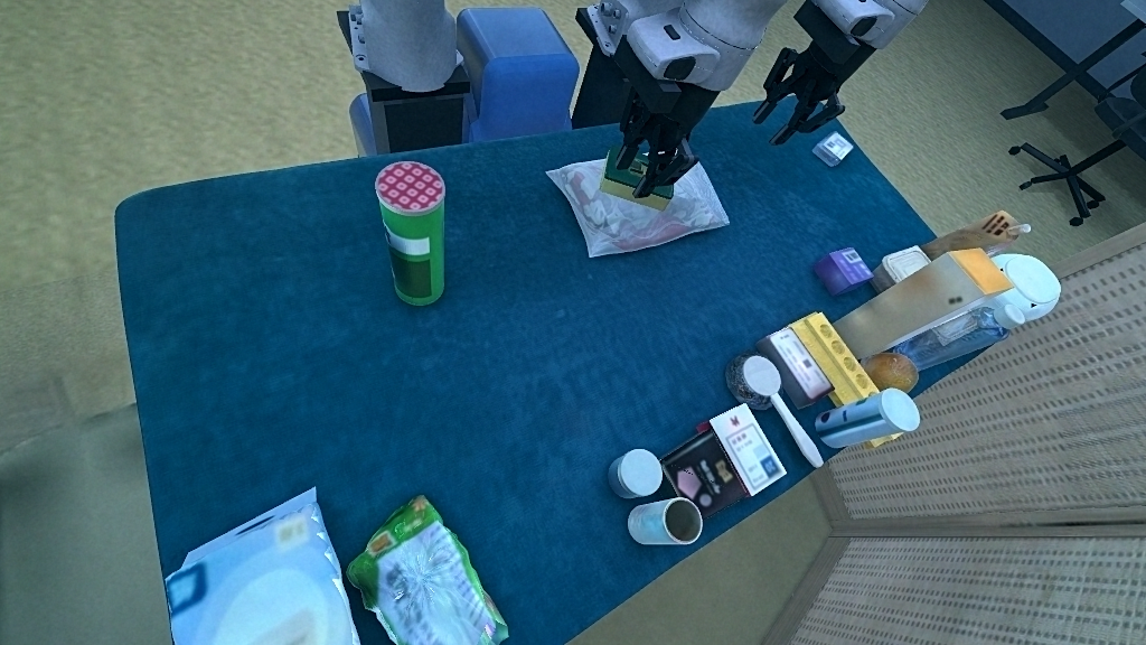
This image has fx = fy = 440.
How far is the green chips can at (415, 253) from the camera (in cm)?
48.8
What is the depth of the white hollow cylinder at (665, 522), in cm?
46.0
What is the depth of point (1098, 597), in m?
0.737
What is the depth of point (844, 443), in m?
0.644
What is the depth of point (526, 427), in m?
0.561
